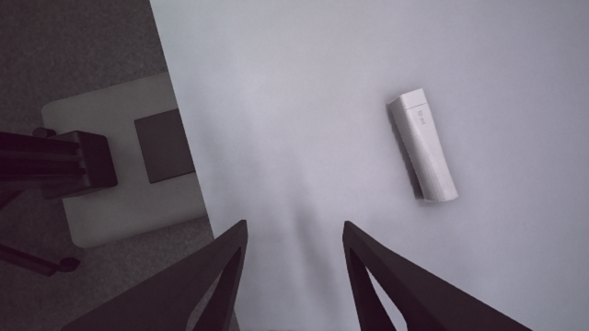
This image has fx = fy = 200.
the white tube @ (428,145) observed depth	15 centimetres
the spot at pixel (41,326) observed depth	76 centimetres
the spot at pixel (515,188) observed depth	17 centimetres
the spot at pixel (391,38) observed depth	17 centimetres
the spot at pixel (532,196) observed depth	17 centimetres
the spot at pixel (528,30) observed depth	17 centimetres
